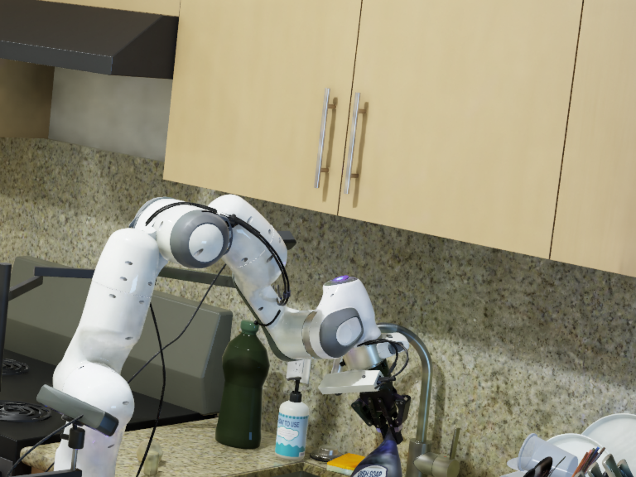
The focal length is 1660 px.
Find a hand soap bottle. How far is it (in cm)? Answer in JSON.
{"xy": [286, 428], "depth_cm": 370.2}
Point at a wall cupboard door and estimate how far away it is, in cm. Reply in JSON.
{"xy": [497, 140], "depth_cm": 315.8}
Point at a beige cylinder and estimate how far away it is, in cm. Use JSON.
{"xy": [148, 469], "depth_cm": 346.3}
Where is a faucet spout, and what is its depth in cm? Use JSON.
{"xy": [426, 373], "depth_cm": 356.7}
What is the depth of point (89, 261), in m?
4.343
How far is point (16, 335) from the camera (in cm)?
442.4
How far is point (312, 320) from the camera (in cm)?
318.6
